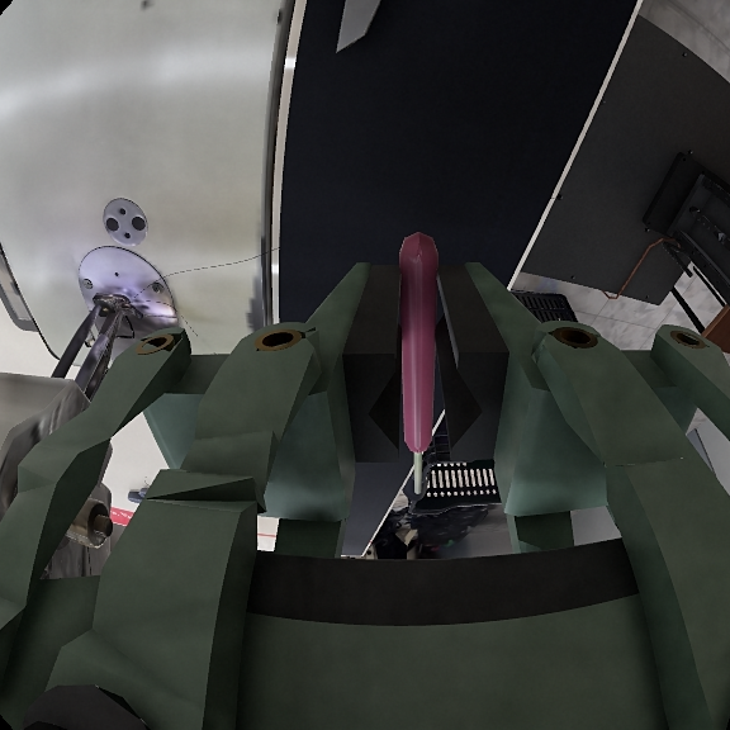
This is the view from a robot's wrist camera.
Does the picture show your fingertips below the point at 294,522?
no
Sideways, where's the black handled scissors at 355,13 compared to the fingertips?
left 1.9 cm
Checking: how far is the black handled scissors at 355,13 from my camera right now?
roughly 7.9 cm
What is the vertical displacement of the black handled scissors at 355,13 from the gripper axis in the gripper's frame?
up 9.0 cm
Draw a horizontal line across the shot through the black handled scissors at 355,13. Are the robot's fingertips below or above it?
below
